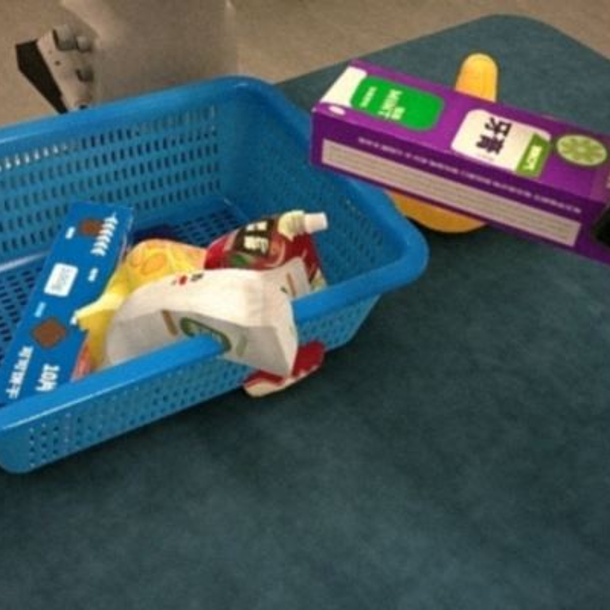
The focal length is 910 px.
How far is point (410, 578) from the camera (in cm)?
57.7
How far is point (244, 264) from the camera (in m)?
0.64
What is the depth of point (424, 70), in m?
1.01
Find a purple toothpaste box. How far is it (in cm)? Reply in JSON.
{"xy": [520, 168], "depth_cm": 45.7}
